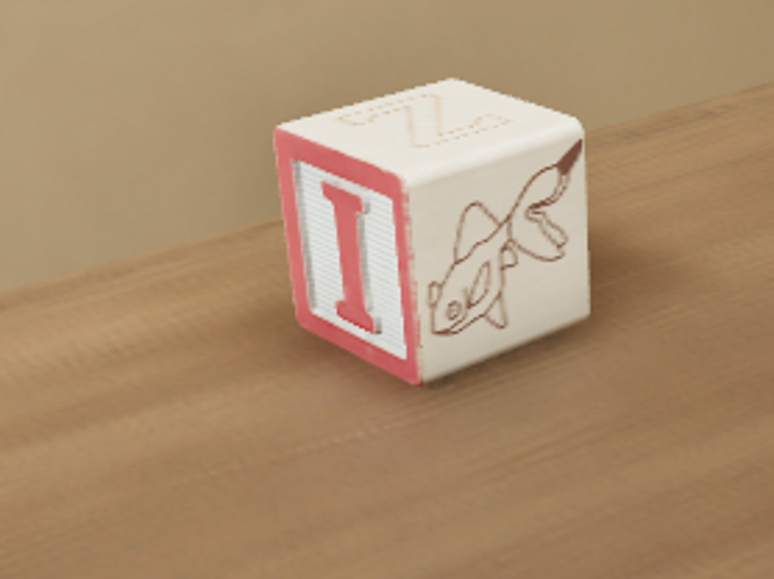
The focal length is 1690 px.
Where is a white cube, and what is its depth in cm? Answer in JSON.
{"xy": [391, 207], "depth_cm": 21.3}
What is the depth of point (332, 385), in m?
0.225
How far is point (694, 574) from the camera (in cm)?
18.2
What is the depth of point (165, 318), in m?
0.246
